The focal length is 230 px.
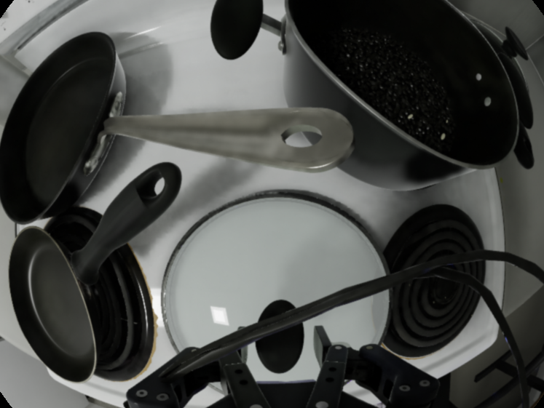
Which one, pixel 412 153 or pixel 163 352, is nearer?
pixel 412 153

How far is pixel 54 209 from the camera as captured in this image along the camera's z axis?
0.164 metres

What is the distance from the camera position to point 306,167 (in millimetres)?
84

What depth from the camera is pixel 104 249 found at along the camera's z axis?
0.452ft

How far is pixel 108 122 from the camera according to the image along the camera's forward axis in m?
0.147

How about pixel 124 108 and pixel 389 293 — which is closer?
pixel 389 293

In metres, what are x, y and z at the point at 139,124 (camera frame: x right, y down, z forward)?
(-0.091, -0.055, 0.132)

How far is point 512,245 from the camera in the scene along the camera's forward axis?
204mm

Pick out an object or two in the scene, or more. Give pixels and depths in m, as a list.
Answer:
- small black frying pan (55, 311): 0.182 m
- large black frying pan (52, 140): 0.207 m

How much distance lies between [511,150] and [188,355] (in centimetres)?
24.5

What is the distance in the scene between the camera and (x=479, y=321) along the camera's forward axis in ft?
0.641

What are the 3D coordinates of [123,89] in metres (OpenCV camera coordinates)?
(-0.172, -0.133, 0.202)

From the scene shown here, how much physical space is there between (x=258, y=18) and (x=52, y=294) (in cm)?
38.0

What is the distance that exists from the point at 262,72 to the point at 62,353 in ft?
1.531

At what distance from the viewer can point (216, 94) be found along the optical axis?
0.756 feet

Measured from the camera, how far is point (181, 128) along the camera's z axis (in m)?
0.121

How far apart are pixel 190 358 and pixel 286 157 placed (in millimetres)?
97

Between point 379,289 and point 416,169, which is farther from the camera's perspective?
point 416,169
